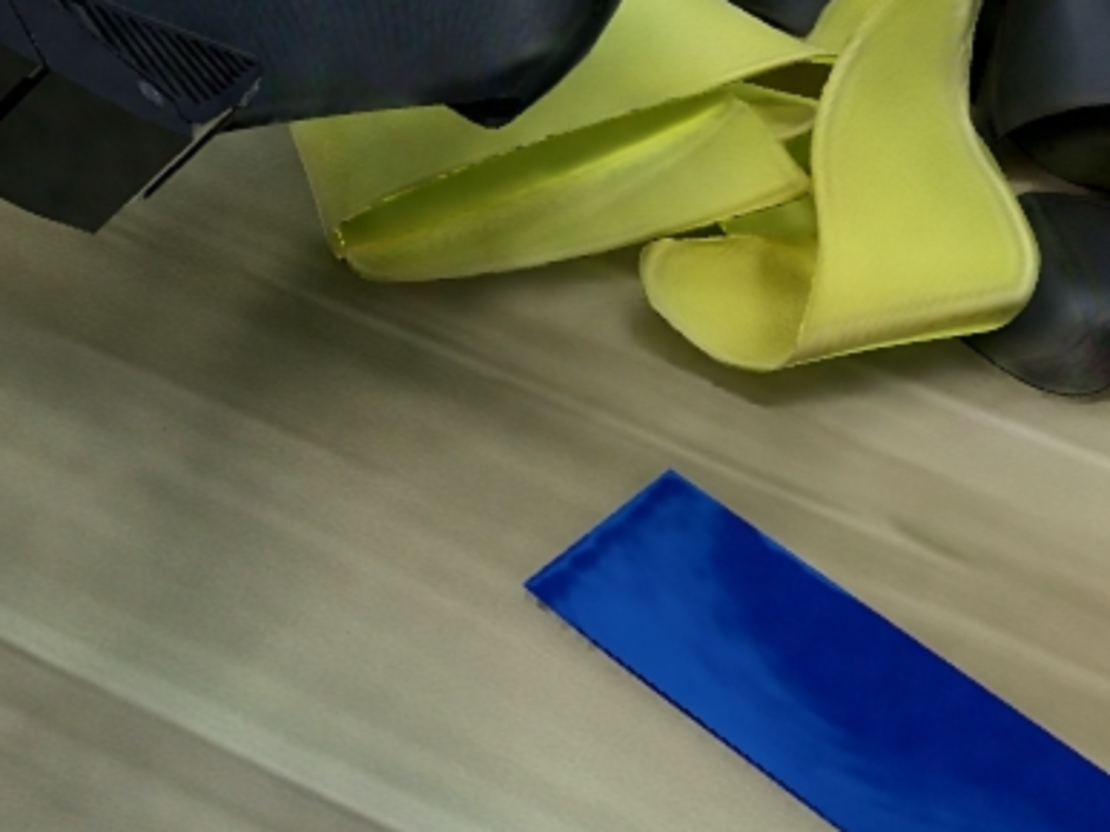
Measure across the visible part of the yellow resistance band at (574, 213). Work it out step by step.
True size ~ 15.3 cm
Endpoints: (353, 269), (968, 115)
Size in the image = sqrt((968 - 353)**2 + (269 - 115)**2) = 634 px
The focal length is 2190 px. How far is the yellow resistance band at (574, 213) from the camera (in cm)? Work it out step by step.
Depth = focal length * true size / size in the image = 2190 * 15.3 / 634 = 52.9 cm
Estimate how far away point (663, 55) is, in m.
0.535
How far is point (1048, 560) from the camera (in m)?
0.473
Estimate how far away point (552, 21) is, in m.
0.415
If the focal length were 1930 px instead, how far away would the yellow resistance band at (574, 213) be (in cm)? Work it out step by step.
Depth = focal length * true size / size in the image = 1930 * 15.3 / 634 = 46.6 cm
